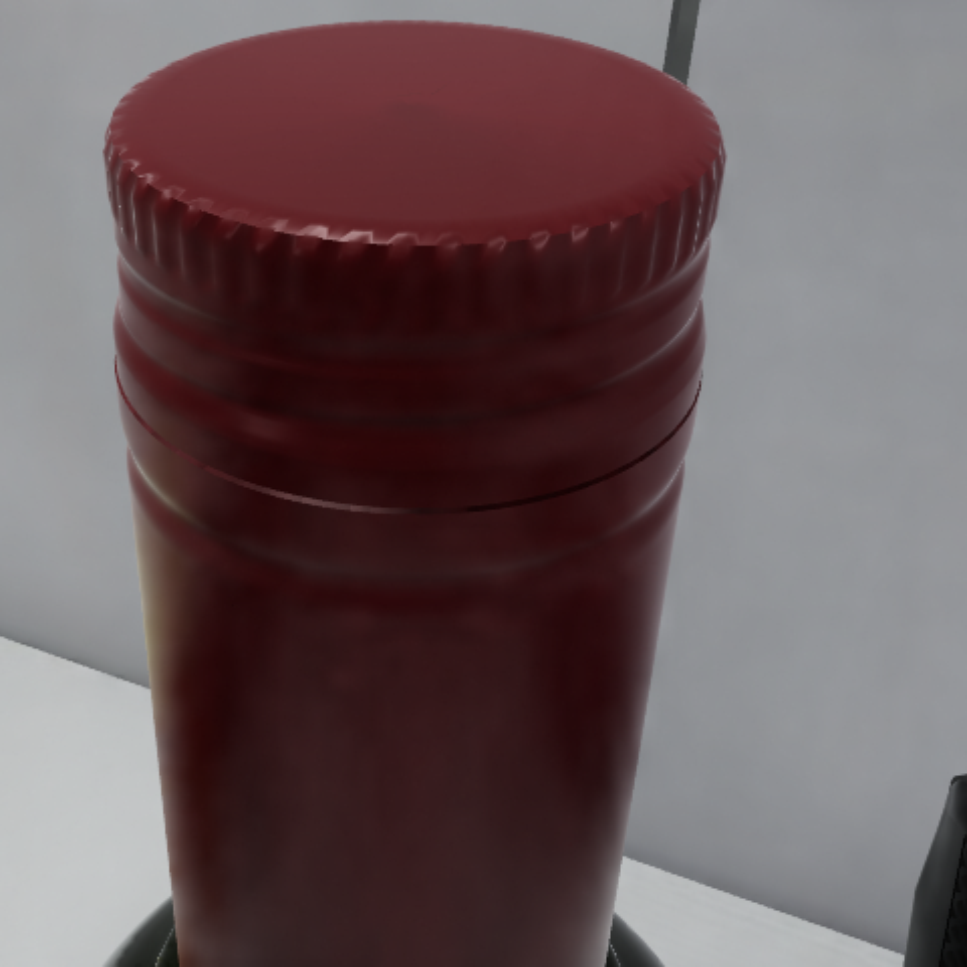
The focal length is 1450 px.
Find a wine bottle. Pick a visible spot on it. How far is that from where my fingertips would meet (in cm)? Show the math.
Where the fingertips would meet: pixel (373, 883), depth ≈ 11.9 cm
Wine bottle: pixel (448, 752), depth ≈ 7.1 cm
Ahead = object depth - fingertip depth = 7.1 - 11.9 = -4.8 cm
Right of the fingertips ≈ 0.3 cm
Down from the fingertips ≈ -2.0 cm
Total distance = √(ahead² + right² + down²) = √((-4.8)² + 0.3² + (-2.0)²) = 5.2 cm
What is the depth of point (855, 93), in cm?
22.2
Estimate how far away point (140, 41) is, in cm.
27.4
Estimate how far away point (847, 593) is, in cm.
27.1
